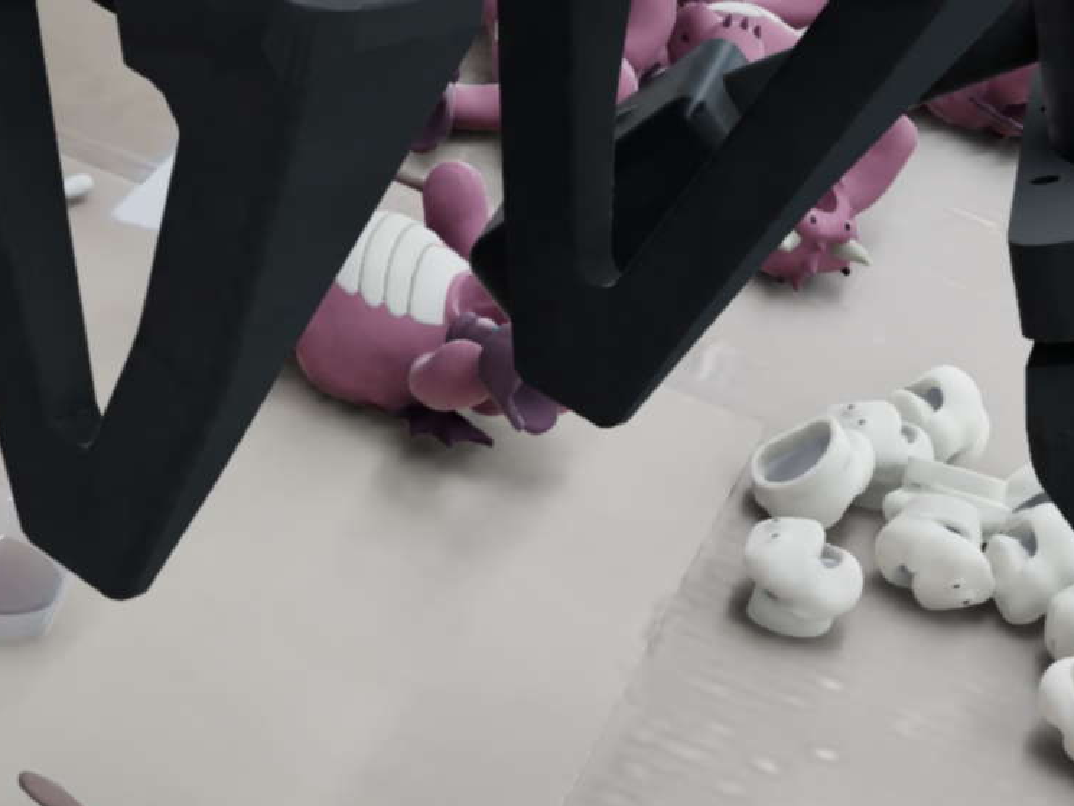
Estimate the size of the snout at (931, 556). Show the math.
Actual size: about 2.4 cm
Edges: (917, 495), (944, 609)
Size in pixels = sqrt((944 - 917)^2 + (609 - 495)^2) = 117 px
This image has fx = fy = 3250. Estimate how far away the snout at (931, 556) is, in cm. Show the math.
Depth = focal length * actual size / size in pixels = 3250 * 2.4 / 117 = 66.7 cm
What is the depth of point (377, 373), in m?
0.655
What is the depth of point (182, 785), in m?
0.535
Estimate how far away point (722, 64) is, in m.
0.464
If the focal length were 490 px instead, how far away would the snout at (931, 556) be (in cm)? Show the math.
Depth = focal length * actual size / size in pixels = 490 * 2.4 / 117 = 10.1 cm
